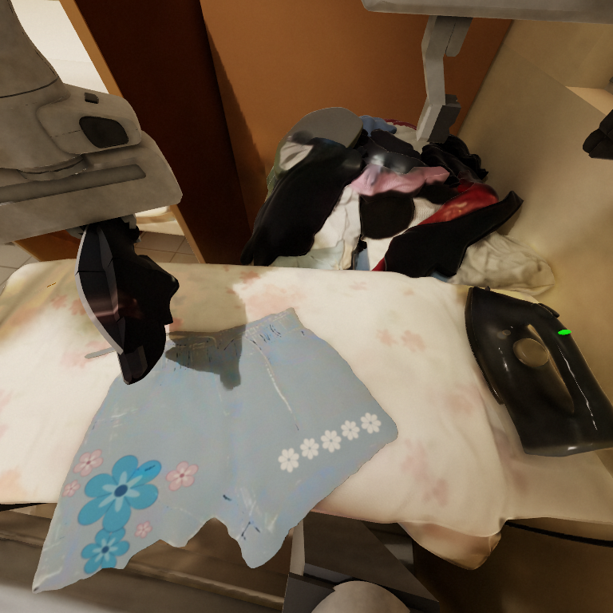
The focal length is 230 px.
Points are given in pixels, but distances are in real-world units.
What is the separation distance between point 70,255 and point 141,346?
155.9 centimetres

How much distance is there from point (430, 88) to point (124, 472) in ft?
1.456

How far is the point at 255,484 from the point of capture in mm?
276

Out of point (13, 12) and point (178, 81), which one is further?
point (178, 81)

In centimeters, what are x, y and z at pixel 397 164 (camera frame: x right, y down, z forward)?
(23.4, -36.4, 60.0)

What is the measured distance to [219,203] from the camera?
3.352ft

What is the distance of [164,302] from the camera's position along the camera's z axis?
0.284 metres

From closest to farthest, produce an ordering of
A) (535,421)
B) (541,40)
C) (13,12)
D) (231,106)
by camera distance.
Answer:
(13,12), (535,421), (541,40), (231,106)

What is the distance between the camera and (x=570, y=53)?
1.603 feet

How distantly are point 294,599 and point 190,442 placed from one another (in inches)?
7.46

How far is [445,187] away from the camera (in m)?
0.567

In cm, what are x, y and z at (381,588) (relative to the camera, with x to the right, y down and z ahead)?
(7.6, 28.4, 23.7)

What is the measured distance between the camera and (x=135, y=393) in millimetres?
329

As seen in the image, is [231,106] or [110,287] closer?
[110,287]

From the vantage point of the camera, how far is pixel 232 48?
2.592 ft

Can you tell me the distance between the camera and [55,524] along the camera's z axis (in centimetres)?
25.8

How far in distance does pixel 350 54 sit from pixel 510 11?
3.235 ft
